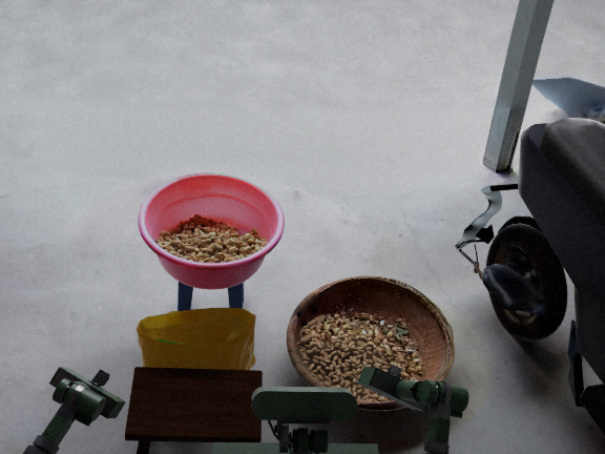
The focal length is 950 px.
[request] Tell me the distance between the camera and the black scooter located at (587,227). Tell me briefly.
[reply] It's 2.49 m away.
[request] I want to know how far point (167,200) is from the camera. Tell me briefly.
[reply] I'd say 2.78 m.
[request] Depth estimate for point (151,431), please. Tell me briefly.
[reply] I'd say 2.39 m.
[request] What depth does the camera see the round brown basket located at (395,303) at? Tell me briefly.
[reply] Roughly 3.00 m.
